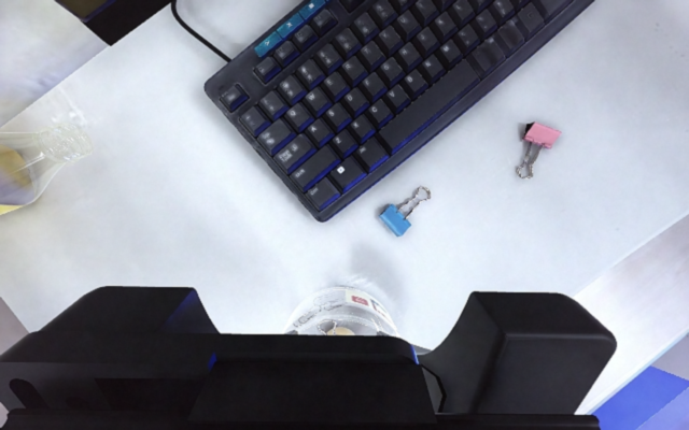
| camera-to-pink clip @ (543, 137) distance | 24 cm |
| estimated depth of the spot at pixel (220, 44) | 24 cm |
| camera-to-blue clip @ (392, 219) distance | 23 cm |
